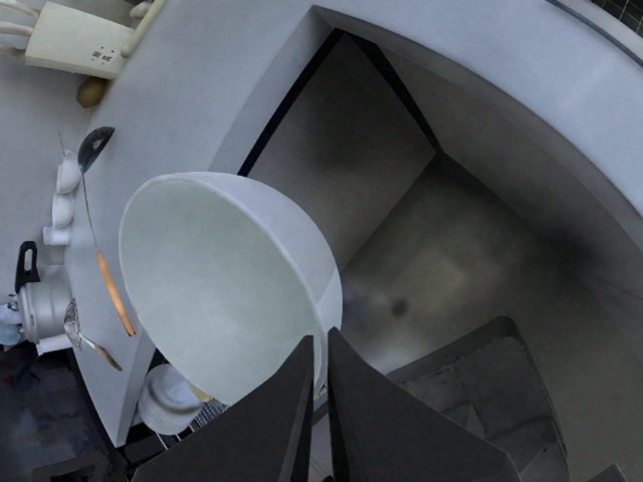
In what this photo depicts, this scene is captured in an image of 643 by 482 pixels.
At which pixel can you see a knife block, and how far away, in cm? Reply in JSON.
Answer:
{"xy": [70, 42], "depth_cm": 31.1}

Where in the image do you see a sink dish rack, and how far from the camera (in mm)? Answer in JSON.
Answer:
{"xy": [556, 4], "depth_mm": 101}

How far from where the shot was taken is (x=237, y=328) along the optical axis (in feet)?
0.540

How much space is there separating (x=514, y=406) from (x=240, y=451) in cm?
83.1

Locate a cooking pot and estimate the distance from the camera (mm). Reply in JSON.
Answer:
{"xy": [49, 284], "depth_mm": 613}

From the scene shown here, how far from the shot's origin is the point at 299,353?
0.251ft

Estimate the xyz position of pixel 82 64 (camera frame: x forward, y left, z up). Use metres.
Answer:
(0.365, 0.467, 0.345)

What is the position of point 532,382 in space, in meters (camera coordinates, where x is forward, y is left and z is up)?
(0.539, -0.526, -0.351)

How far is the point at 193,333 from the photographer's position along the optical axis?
0.154 metres

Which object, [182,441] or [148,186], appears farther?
[148,186]

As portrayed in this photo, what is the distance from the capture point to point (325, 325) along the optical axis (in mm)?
87

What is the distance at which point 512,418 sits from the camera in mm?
556

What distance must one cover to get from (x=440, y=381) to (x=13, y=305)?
129.1 centimetres

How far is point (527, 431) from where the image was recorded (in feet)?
1.640

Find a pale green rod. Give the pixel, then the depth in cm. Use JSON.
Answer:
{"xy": [144, 27], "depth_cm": 38.1}

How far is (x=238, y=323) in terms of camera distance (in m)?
0.166

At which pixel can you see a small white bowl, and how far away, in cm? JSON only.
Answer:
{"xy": [70, 172], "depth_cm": 53.0}

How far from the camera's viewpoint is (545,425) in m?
0.477

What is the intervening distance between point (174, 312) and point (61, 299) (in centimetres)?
86.6

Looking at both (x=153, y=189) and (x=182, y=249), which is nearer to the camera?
(x=153, y=189)

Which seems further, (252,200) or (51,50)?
(51,50)

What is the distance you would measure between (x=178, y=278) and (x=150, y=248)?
2.7cm
